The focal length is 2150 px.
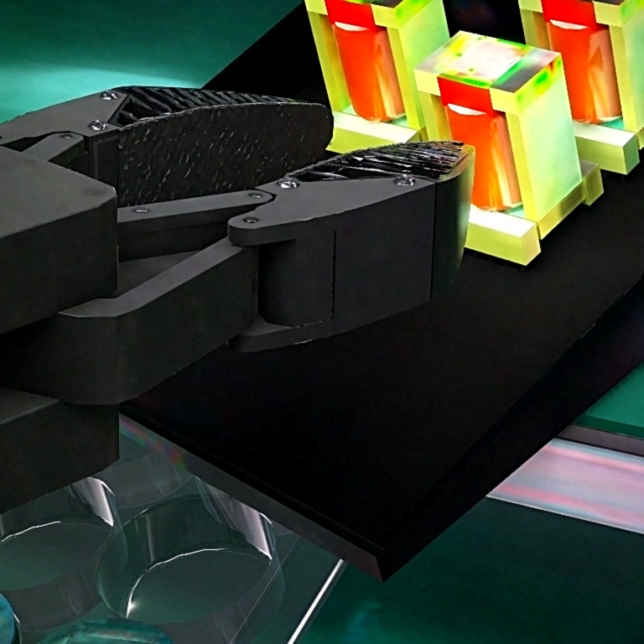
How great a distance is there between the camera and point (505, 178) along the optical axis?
21.42 inches

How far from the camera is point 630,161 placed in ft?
1.867

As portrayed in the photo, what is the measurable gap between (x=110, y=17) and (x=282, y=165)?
220 mm

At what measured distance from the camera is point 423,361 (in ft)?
1.741

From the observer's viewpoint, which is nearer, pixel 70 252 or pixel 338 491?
pixel 70 252

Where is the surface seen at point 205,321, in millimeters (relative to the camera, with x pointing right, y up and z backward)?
(-23, 0, -415)

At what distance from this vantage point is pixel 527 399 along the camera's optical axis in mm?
492

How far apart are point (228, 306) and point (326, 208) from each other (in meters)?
0.030

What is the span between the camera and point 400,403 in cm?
52.0

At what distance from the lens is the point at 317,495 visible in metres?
0.499

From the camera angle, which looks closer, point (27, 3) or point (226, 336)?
point (226, 336)

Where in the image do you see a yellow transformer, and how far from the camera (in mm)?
(501, 78), 530 mm

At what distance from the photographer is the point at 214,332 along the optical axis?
1.376 ft

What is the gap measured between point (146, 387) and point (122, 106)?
4.55 inches

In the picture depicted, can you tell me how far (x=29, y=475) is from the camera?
0.395m

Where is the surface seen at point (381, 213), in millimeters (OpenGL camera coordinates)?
(12, 22, -440)

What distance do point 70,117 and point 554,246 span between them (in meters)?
0.139

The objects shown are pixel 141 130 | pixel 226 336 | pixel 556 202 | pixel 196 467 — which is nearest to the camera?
pixel 226 336
